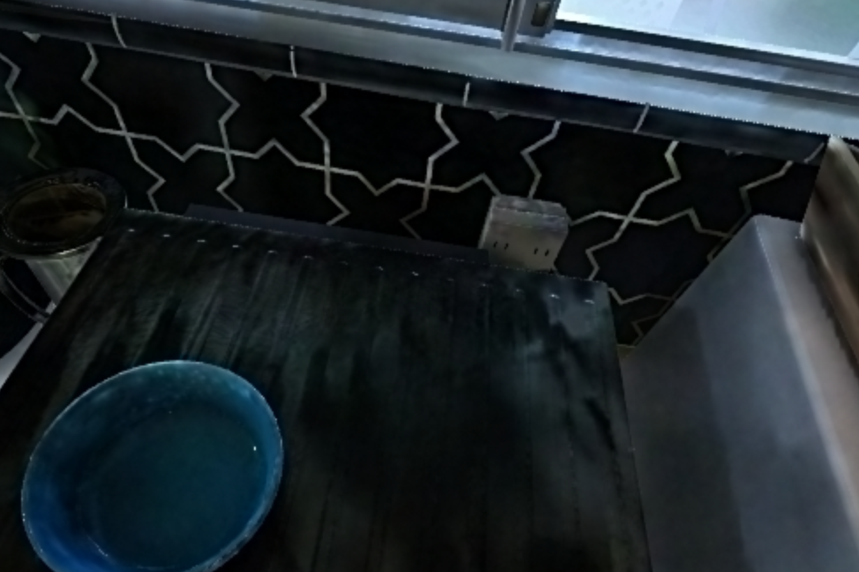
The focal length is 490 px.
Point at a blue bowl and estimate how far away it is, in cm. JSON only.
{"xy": [97, 512], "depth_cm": 25.5}
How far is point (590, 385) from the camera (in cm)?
35.1
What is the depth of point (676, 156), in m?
0.448
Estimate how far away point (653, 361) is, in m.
0.506
